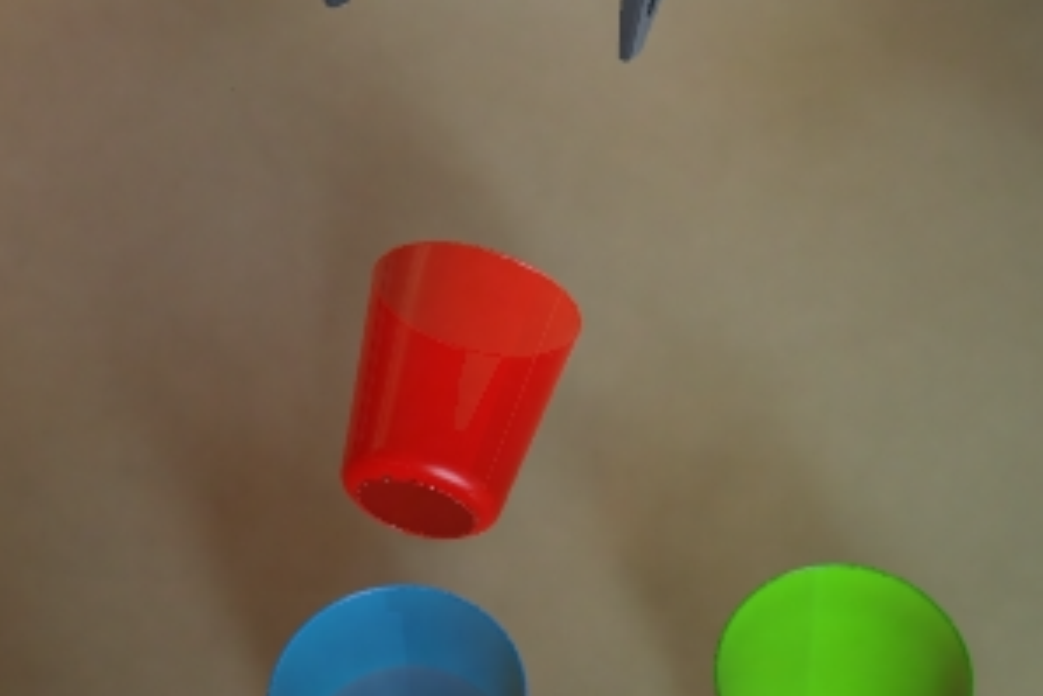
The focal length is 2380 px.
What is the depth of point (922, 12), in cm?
98.7
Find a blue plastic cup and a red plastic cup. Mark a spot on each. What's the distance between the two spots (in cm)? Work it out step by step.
Blue plastic cup: pixel (390, 680), depth ≈ 75.7 cm
Red plastic cup: pixel (425, 470), depth ≈ 79.0 cm
Offset across the image ≈ 6.5 cm
Depth offset = 79.0 - 75.7 = 3.3 cm
Straight-line distance = √(offset across the image² + depth offset²) = √(6.5² + 3.3²) = 7.3 cm
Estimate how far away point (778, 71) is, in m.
0.968
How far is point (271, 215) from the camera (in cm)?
92.5
